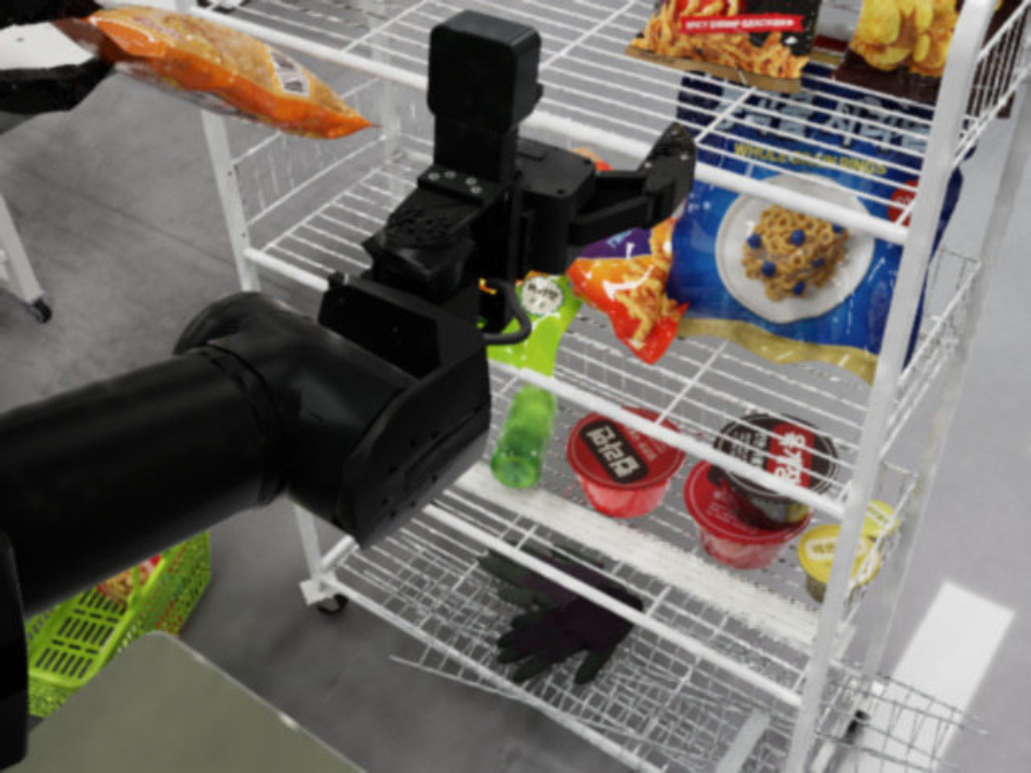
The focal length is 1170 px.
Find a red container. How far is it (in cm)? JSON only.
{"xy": [701, 506], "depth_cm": 122.2}
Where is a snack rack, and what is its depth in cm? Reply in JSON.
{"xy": [869, 461], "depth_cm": 89.1}
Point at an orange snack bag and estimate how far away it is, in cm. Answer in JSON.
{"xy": [131, 41], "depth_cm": 77.1}
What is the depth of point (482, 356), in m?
0.525
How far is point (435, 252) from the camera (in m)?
0.558
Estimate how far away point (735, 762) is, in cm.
134.8
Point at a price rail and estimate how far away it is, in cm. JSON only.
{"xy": [622, 549], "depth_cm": 125.7}
